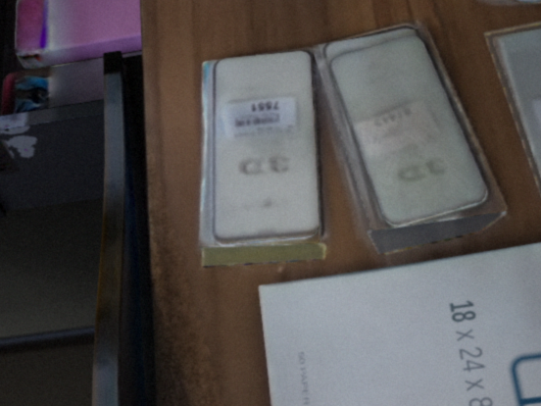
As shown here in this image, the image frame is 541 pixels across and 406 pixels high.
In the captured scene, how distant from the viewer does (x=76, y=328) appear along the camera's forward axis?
1063mm

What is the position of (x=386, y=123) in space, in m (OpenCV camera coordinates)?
(0.075, -0.052, 0.645)

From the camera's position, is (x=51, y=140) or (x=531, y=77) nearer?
(x=531, y=77)

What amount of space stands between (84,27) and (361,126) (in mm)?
362

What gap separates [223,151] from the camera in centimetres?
65.1

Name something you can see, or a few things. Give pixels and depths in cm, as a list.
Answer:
- screen protector packet [251,171]: 64.1 cm

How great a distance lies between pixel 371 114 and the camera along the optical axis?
0.650 m

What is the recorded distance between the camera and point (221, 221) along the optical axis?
0.624 metres

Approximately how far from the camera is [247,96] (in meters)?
0.671

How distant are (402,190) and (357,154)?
0.041m

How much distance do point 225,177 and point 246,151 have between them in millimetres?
24

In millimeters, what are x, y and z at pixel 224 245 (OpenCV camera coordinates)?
(-29, 27, 617)

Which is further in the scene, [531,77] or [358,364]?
[531,77]

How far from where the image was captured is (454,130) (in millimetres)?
636

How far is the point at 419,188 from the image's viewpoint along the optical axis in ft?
2.026

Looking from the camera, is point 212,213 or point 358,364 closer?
point 358,364

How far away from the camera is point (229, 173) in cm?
64.2

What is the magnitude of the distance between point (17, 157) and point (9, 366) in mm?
398
